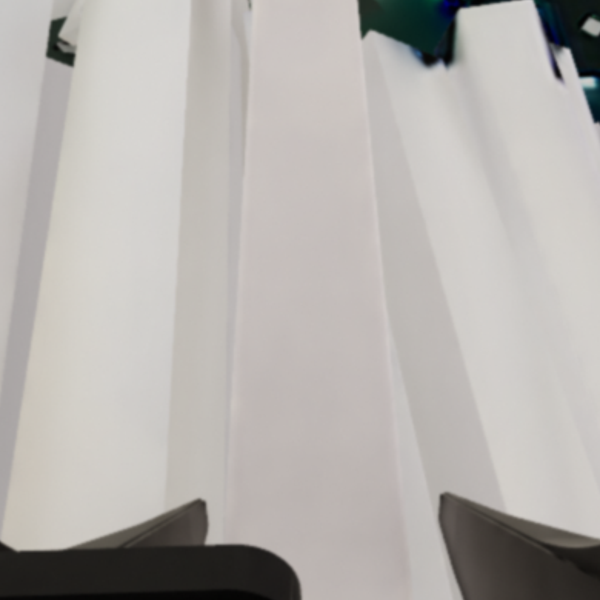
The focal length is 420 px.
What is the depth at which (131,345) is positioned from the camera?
17.2 cm

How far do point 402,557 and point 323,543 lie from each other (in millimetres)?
21

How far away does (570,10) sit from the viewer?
84.9 centimetres

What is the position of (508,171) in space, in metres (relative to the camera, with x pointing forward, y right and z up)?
(0.257, 0.138, 0.088)

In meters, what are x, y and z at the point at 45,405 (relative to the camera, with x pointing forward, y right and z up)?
(0.174, -0.094, -0.035)

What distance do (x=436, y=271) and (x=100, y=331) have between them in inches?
6.12

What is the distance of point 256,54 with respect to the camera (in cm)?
16.9

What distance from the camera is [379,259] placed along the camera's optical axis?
0.15m

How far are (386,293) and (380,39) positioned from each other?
16.9cm

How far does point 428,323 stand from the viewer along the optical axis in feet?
0.73

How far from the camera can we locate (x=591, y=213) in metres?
0.25

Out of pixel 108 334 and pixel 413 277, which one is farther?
pixel 413 277

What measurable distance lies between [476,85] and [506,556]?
27.0cm

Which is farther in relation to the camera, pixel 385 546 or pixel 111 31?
pixel 111 31

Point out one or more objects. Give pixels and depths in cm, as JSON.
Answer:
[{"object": "thick foam bar", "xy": [79, 446], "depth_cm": 17.1}, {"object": "long white foam bar", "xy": [340, 497], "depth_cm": 13.3}]

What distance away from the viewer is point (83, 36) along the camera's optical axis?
0.19 meters

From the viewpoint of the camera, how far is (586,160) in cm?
25.3

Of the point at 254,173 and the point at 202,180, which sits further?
the point at 202,180
